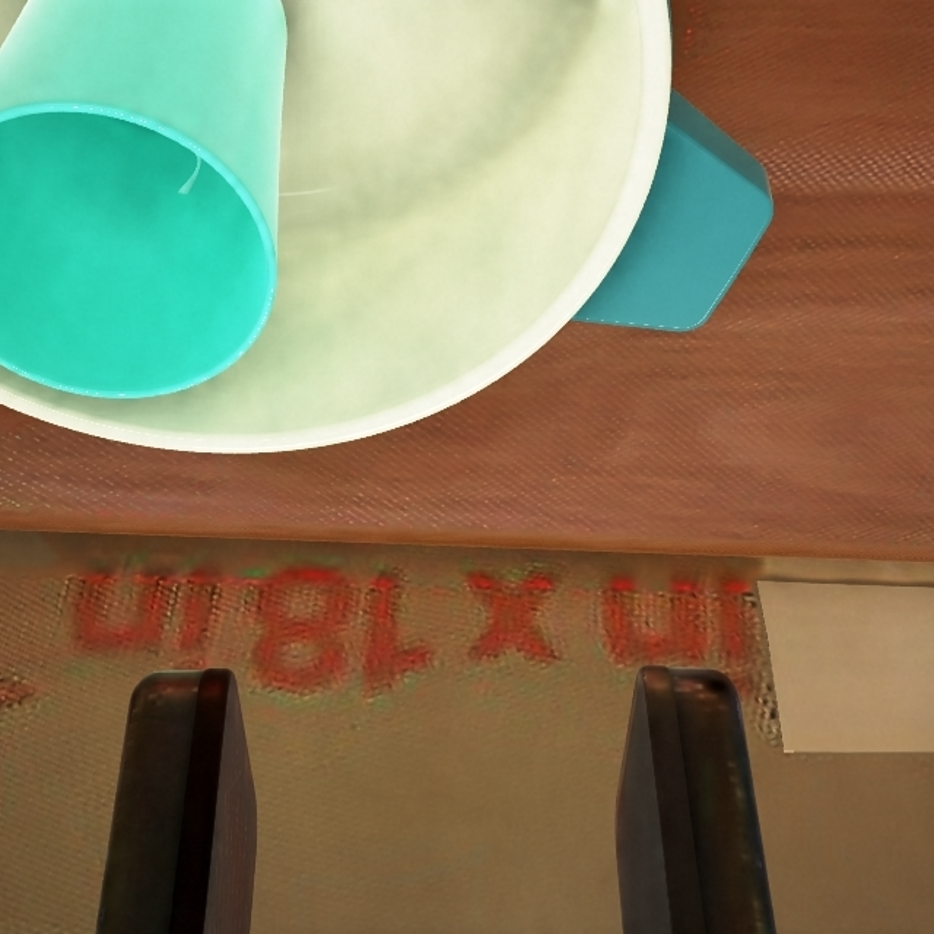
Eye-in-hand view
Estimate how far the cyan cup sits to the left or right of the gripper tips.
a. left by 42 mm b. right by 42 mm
a
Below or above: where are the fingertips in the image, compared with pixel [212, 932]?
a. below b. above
b
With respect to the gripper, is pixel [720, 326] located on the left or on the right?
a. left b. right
b
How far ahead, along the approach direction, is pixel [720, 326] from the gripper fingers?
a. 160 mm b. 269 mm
a
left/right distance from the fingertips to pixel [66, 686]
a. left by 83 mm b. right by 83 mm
a
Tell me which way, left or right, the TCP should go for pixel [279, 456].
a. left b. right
a
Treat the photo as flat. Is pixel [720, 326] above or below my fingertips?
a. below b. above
b
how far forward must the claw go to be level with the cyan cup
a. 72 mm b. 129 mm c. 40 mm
b
